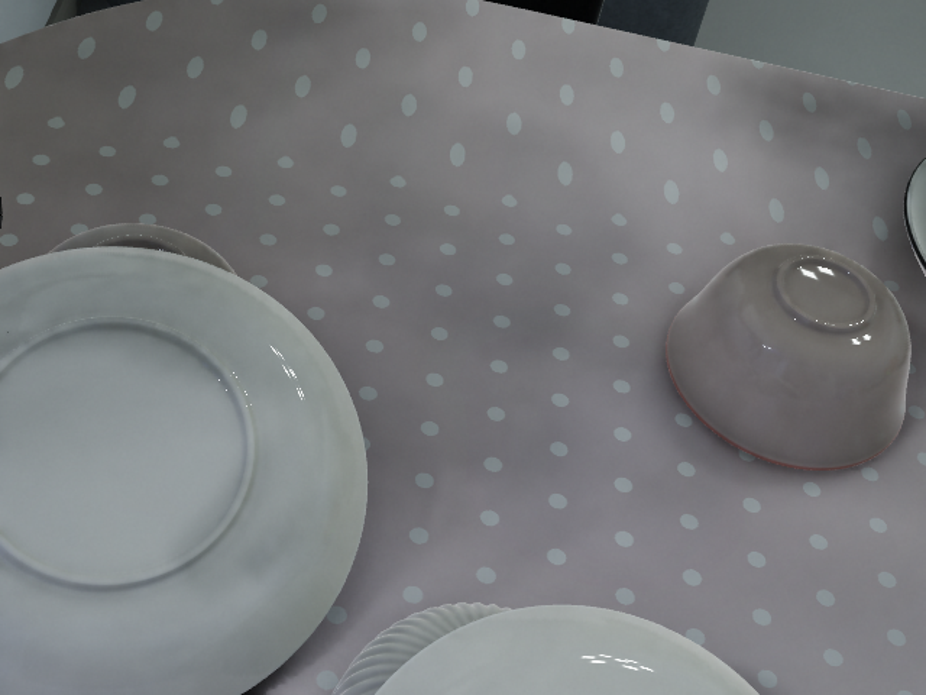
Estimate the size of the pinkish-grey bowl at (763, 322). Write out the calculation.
Real size ≈ 11.8 cm
Edges: (716, 276), (886, 447)
Apparent size = √((886 - 716)² + (447 - 276)²) = 241 px
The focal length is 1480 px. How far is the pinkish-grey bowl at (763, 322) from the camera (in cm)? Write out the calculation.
Distance from the camera = focal length · real size / apparent size = 1480 · 11.8 / 241 = 72.5 cm
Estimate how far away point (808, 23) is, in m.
2.455
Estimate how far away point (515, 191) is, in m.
0.819
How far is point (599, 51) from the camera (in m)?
0.924
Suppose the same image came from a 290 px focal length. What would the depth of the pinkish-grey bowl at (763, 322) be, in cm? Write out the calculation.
Distance from the camera = focal length · real size / apparent size = 290 · 11.8 / 241 = 14.2 cm
